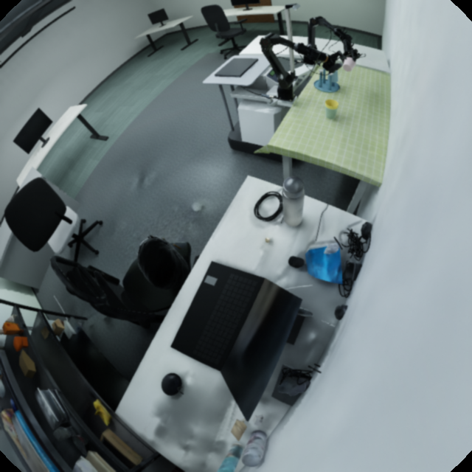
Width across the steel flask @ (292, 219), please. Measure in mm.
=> 72 mm
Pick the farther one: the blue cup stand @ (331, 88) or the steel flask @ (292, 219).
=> the blue cup stand
